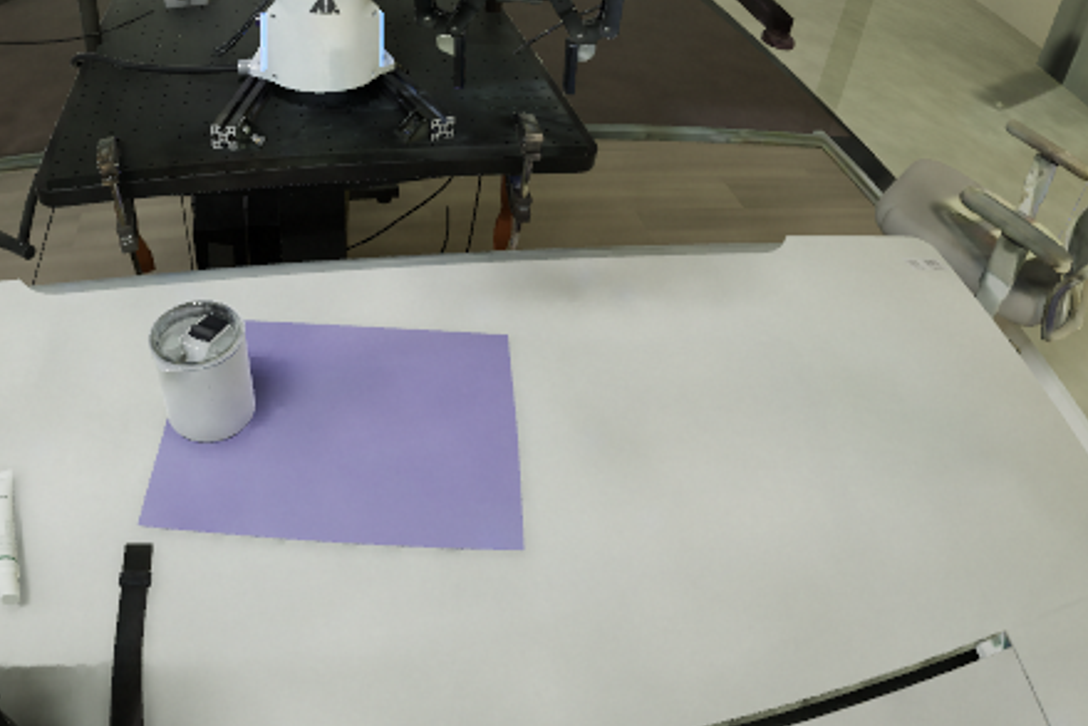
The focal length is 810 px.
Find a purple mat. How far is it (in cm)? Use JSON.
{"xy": [363, 454], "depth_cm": 72.1}
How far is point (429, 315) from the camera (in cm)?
85.7
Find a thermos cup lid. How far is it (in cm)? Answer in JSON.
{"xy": [174, 348], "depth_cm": 66.6}
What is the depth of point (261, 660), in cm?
58.1
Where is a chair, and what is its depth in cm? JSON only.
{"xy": [992, 239], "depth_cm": 157.2}
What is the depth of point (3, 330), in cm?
80.8
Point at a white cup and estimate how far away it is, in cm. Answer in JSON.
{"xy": [216, 397], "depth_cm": 67.8}
